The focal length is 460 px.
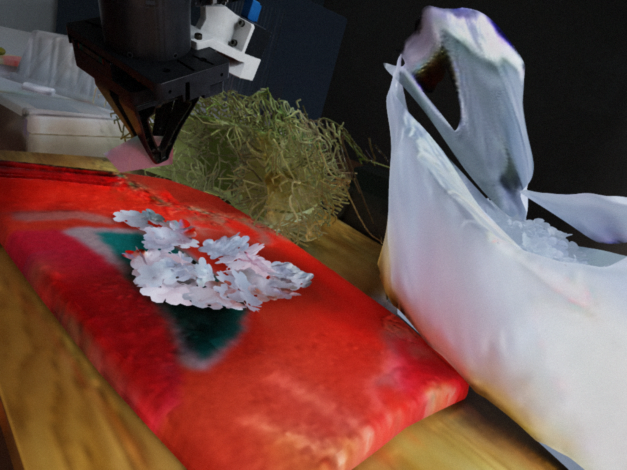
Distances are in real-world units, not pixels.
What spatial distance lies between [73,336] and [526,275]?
24.4 cm

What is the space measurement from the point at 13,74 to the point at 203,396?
78.7 cm

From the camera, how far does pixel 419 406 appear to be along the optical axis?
262mm

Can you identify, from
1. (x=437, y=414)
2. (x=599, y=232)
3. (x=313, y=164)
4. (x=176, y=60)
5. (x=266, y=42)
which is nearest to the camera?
(x=437, y=414)

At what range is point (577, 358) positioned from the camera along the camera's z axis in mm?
229

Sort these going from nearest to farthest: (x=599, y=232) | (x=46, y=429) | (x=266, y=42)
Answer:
1. (x=46, y=429)
2. (x=599, y=232)
3. (x=266, y=42)

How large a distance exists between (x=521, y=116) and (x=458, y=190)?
7.4cm

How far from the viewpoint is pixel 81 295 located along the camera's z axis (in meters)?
0.26

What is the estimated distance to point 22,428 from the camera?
0.19 m

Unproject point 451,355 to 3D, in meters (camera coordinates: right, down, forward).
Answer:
(0.088, 0.077, 0.291)

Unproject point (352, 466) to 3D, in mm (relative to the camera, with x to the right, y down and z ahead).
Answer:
(19, 111, 218)

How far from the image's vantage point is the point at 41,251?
29.6 centimetres

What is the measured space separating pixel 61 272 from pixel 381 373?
20.5cm

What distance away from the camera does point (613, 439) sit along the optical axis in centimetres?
23.0

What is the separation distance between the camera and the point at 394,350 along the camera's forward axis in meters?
0.30

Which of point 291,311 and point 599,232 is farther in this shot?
point 599,232

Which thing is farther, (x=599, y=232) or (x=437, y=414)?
(x=599, y=232)

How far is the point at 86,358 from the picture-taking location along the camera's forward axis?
9.46 inches

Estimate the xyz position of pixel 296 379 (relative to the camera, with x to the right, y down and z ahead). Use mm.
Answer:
(-9, 77, 244)

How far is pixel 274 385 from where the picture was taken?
23.8cm

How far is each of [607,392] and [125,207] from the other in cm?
37.0

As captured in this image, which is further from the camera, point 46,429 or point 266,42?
point 266,42

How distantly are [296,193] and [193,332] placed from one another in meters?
0.23
